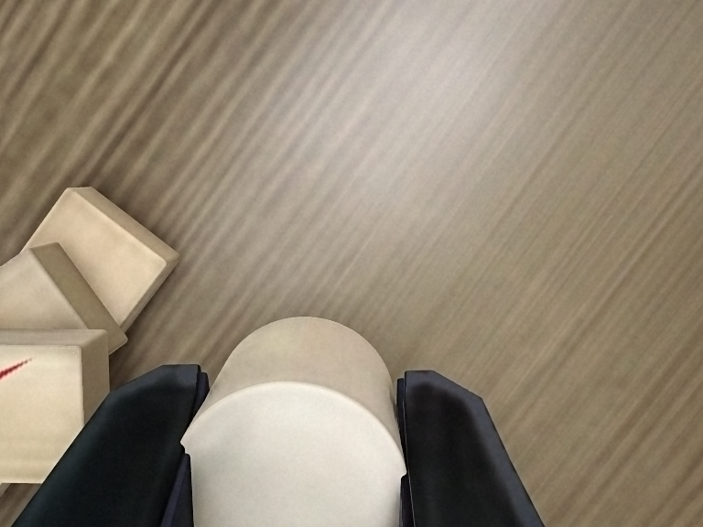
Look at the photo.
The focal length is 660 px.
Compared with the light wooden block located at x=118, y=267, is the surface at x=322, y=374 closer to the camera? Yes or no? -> yes
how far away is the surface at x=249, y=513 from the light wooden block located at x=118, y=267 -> ~9.5 centimetres
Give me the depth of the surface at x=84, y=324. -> ~14.6 centimetres
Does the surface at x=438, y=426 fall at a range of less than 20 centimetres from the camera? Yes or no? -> yes
